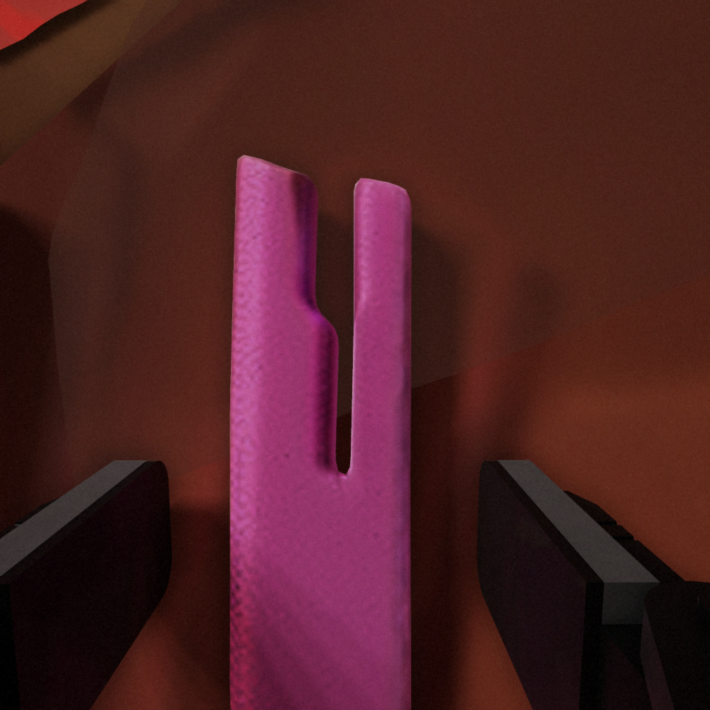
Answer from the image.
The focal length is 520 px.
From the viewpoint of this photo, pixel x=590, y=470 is 89 mm away.
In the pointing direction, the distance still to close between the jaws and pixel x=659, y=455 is 10 mm.
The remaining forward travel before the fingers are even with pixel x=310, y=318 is 8 mm.
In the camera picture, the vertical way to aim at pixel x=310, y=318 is up.
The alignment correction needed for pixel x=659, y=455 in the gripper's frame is 58 mm right and 8 mm up.
